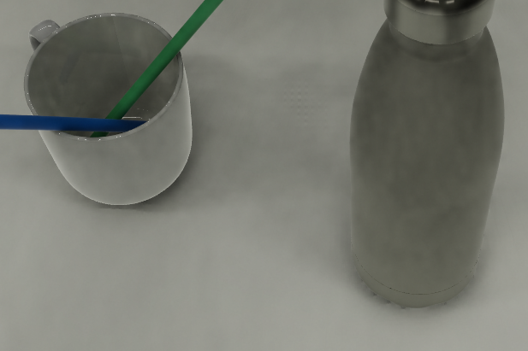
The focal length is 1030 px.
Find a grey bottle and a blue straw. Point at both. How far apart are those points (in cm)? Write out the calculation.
Grey bottle: pixel (411, 181), depth ~ 46.0 cm
Blue straw: pixel (19, 123), depth ~ 52.4 cm
Gap across the image ~ 18.5 cm
Depth gap = 52.4 - 46.0 = 6.4 cm
Total distance = sqrt(gap across the image**2 + depth gap**2) = sqrt(18.5**2 + 6.4**2) = 19.6 cm
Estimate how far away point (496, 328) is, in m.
0.56
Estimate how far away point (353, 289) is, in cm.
58.5
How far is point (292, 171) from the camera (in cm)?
63.7
